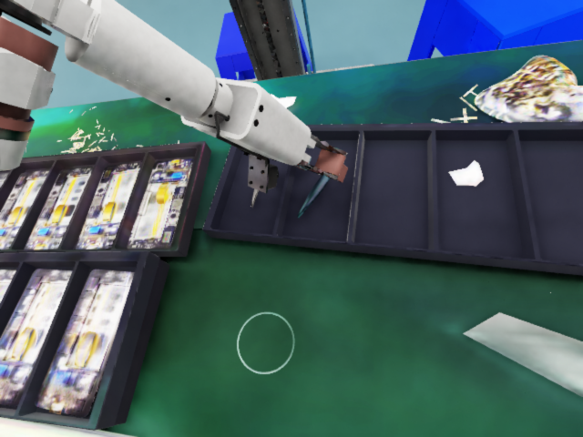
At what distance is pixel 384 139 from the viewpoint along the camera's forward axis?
42.6 cm

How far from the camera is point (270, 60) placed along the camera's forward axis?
854 millimetres

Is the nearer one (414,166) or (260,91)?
(260,91)

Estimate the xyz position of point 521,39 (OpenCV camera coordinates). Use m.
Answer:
(0.462, -0.360, 0.593)

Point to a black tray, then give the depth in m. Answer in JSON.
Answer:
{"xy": [105, 402], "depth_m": 0.303}

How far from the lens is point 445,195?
14.55 inches

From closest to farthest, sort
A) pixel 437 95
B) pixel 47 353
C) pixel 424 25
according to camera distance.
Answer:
pixel 47 353, pixel 437 95, pixel 424 25

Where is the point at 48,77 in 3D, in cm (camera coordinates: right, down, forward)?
(-12.2, -7.1, 14.8)

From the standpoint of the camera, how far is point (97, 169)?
1.655 feet

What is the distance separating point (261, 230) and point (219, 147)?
188 mm

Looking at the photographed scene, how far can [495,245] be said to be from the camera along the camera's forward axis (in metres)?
0.331

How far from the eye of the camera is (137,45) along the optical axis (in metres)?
0.162

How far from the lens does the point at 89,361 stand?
0.339m

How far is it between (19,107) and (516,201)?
44.5cm

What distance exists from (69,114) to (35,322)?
1.553 ft

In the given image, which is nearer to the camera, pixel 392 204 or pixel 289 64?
pixel 392 204

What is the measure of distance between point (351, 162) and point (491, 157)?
0.581 feet

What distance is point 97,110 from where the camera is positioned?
627 millimetres
